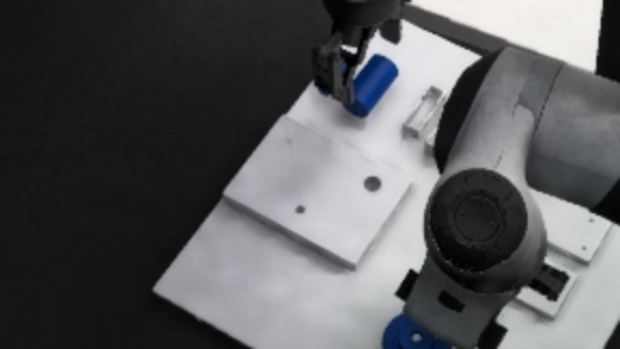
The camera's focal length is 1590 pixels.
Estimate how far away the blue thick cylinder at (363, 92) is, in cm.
159.0
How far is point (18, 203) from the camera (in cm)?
154.4
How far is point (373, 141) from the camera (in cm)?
156.5
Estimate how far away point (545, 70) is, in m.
1.17
